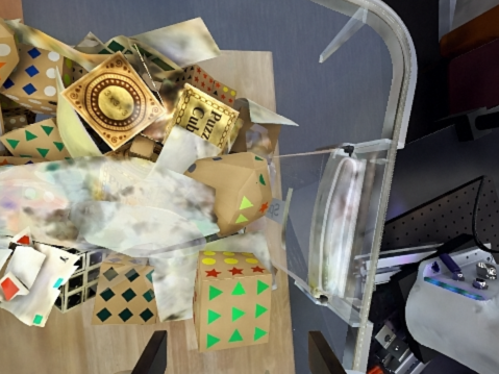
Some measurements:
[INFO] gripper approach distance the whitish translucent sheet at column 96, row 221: 4.7 centimetres
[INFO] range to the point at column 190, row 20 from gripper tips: 22.3 centimetres
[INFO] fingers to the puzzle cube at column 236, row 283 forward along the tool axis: 2.3 centimetres
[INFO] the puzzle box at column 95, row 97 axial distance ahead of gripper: 3.3 centimetres
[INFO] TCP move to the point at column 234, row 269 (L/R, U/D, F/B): 0.1 centimetres to the left, 2.9 centimetres up, 3.5 centimetres forward
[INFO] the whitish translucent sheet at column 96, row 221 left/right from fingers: 12.1 centimetres to the left
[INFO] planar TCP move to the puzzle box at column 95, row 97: 11.6 centimetres to the left, 16.8 centimetres up
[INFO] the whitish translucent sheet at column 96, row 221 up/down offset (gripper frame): 6.5 centimetres up
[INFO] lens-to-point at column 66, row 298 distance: 21.2 centimetres
